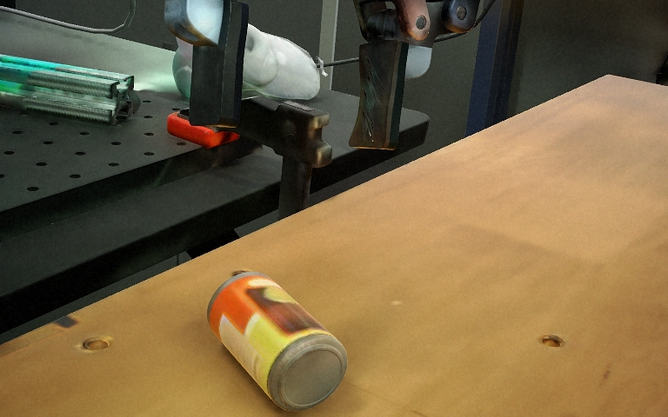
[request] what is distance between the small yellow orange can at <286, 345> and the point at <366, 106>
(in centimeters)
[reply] 9.0
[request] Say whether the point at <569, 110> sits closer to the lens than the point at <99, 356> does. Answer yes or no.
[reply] no
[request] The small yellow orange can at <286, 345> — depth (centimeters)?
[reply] 29.0
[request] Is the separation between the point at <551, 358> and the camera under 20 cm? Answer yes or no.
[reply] no
